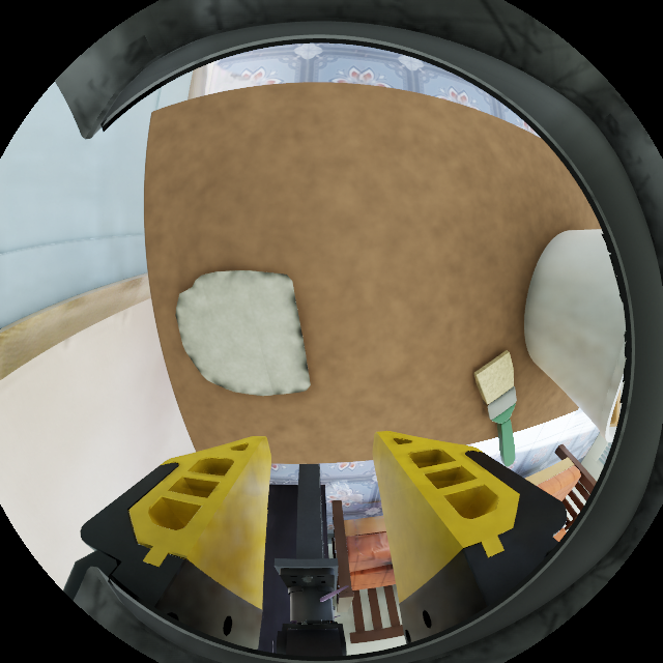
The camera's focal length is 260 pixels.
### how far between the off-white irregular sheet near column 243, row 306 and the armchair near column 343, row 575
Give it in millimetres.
1388 mm

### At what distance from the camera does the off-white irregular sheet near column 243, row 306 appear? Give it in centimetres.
18.7 cm

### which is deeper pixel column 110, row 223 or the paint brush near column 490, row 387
pixel column 110, row 223

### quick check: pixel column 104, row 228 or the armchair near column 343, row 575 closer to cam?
pixel column 104, row 228

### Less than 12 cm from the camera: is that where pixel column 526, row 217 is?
no

